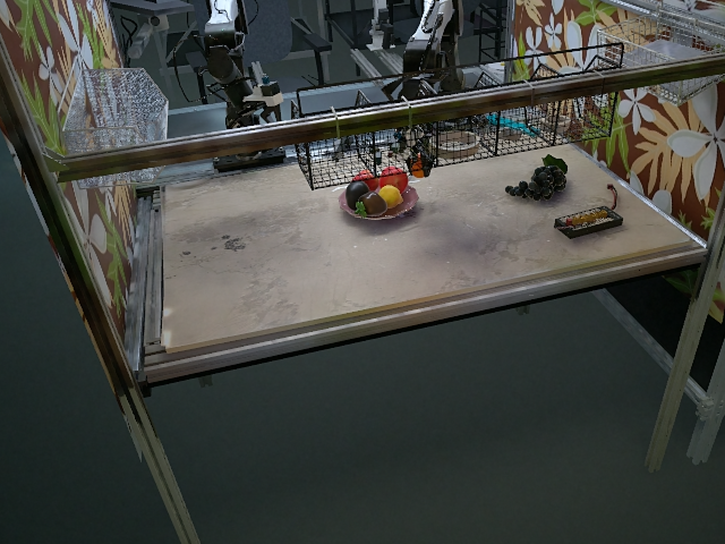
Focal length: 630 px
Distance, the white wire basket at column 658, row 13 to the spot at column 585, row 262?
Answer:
~55 centimetres
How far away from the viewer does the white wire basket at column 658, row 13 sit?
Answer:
~130 centimetres
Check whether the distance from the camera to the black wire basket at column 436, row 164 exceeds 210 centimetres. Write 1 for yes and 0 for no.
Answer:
0
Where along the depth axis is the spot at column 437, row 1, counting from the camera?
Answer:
~145 centimetres
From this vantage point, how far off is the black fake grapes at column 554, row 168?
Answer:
~150 centimetres
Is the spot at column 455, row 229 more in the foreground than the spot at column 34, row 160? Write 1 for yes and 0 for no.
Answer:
0
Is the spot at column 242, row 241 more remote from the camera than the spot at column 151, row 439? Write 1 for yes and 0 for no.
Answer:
1
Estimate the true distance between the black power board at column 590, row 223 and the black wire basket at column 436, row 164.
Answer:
~46 centimetres
